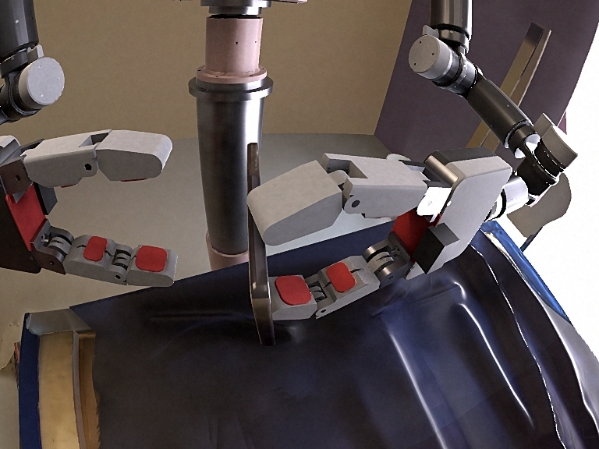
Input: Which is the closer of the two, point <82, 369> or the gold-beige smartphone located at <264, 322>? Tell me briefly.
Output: I'd say the gold-beige smartphone located at <264, 322>.
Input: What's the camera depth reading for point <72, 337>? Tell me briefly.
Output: 28.7 centimetres.
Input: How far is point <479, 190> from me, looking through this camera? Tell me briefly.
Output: Somewhere near 22.3 centimetres.
